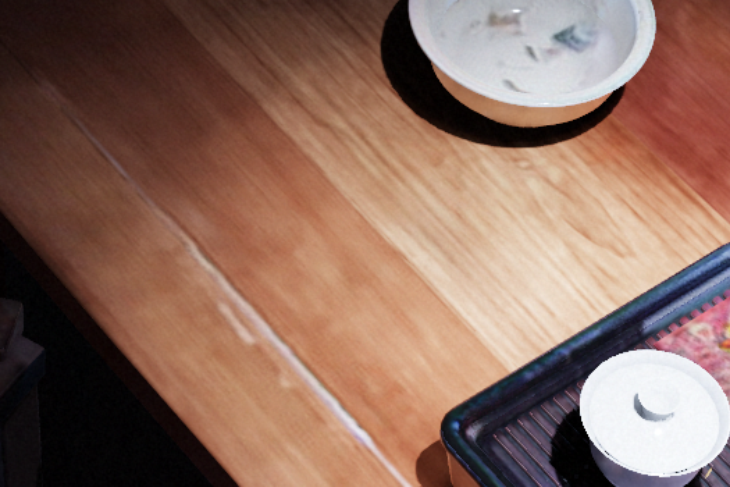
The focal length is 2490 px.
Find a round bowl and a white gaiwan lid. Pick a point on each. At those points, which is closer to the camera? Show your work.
Round bowl: pixel (544, 54), depth: about 175.9 cm
White gaiwan lid: pixel (629, 422), depth: about 143.7 cm
Comparison: 143.7 < 175.9
Answer: white gaiwan lid
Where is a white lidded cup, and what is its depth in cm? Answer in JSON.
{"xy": [612, 468], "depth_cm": 144.1}
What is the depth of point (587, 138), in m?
1.723
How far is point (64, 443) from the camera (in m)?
2.328
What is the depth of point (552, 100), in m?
1.653
